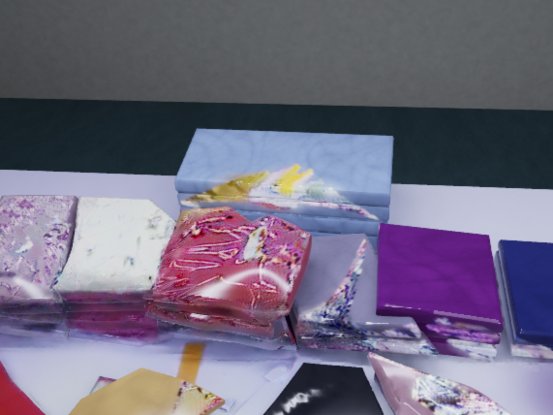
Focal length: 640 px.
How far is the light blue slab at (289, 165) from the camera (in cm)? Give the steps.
Real size: about 66.0 cm
Edges: (183, 159), (392, 171)
Size in the image = sqrt((392 - 183)^2 + (171 - 159)^2) = 209 px
Depth = focal length * real size / size in the image = 640 * 66.0 / 209 = 202.1 cm
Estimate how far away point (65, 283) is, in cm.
171.3
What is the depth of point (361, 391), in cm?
156.4
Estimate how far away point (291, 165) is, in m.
1.98
